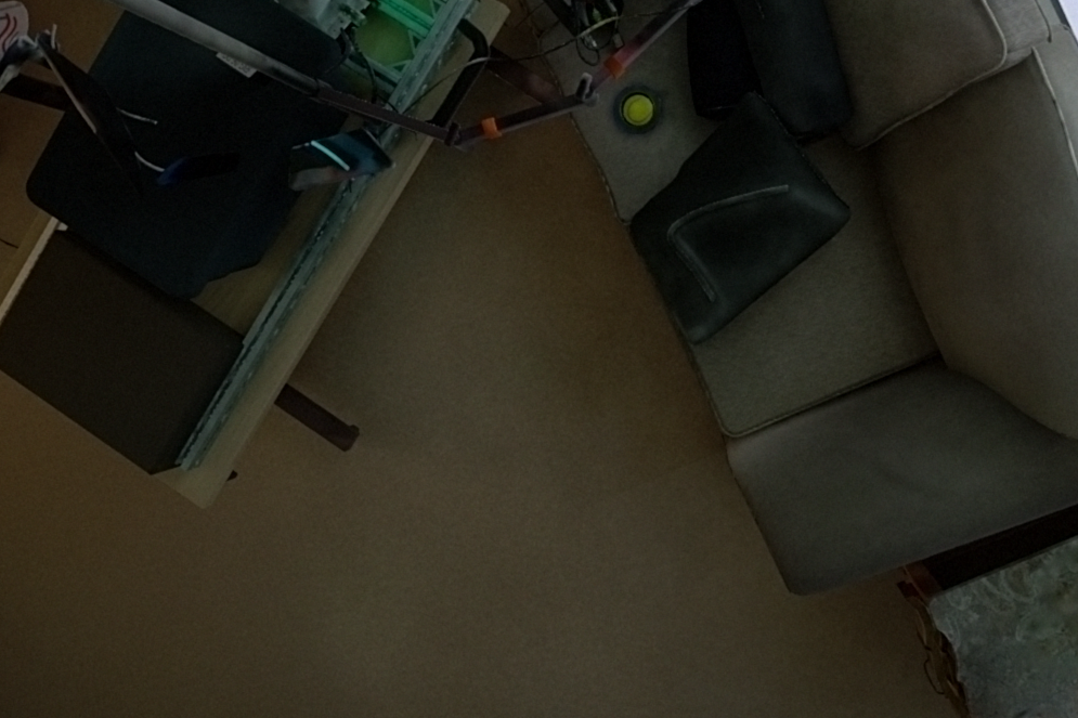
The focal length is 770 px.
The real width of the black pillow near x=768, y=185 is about 1.3 feet.
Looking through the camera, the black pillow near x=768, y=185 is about 5.1 feet away.
